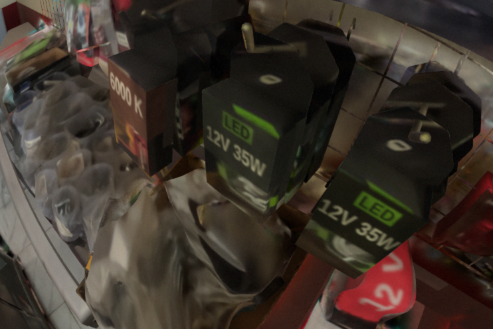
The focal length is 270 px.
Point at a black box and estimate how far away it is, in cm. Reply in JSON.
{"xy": [234, 131], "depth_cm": 14.9}
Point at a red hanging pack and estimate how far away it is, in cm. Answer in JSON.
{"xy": [472, 219], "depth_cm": 19.2}
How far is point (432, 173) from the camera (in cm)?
12.3
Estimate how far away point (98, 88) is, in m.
0.460
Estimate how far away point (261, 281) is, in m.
0.226
